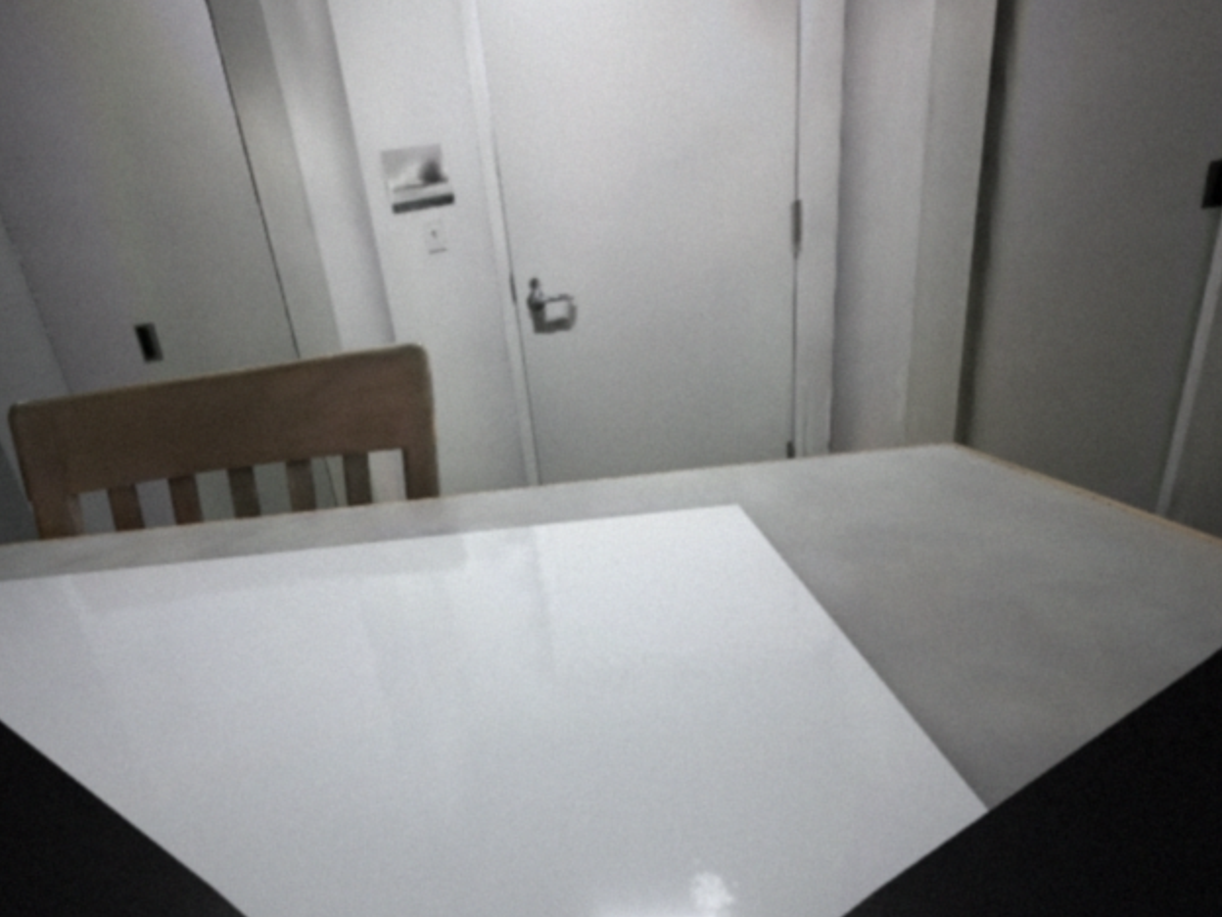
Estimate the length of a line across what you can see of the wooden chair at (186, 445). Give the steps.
Real size ≈ 42.5 cm
Edge pixels: (18, 464), (436, 417)
Size in pixels = √((436 - 18)² + (464 - 417)²) = 421 px
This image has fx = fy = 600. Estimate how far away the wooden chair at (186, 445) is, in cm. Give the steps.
Depth = focal length × real size / size in pixels = 600 × 42.5 / 421 = 60.6 cm
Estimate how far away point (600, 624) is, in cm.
26.0
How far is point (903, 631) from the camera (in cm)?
23.3
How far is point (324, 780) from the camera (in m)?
0.191
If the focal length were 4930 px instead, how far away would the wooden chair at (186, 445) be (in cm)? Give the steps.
Depth = focal length × real size / size in pixels = 4930 × 42.5 / 421 = 497.7 cm
